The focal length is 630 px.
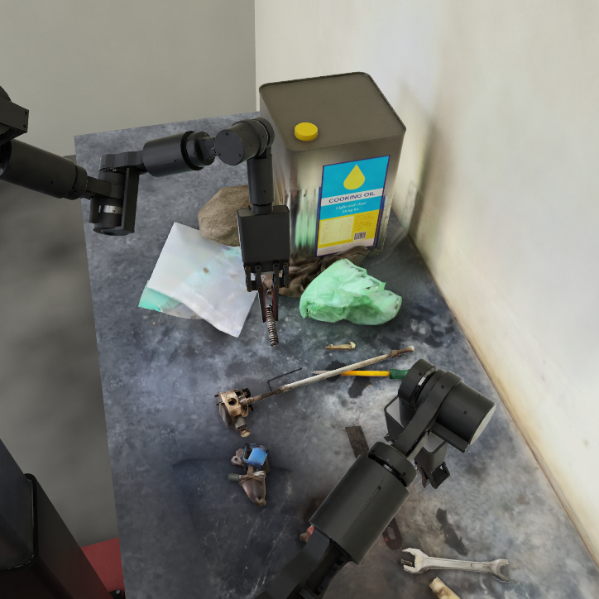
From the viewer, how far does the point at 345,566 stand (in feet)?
3.355

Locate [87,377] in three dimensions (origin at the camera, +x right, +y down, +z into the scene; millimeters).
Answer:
(-701, 258, 2099)

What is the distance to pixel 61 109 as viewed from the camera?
267.5cm

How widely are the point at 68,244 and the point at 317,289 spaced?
1.573 meters

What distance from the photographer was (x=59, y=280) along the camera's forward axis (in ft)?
7.773

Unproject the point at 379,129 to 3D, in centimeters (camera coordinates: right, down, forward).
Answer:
(15.6, -33.2, 123.6)

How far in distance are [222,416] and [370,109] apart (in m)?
0.672

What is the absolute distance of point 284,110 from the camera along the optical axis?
4.154 ft

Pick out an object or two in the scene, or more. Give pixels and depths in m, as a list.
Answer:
- green plastic bag (333, 287): 1.248 m
- silver open end spanner (437, 563): 1.025 m

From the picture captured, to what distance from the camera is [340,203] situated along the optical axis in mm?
1313

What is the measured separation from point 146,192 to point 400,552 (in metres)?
1.035

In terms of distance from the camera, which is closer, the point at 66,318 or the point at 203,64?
the point at 66,318

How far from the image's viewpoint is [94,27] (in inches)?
96.95

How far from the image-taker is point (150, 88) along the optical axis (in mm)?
2717

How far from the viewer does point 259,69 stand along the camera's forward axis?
2724mm

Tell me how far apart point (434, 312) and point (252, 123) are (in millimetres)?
585

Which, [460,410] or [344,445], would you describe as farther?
[344,445]

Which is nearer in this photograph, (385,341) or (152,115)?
(385,341)
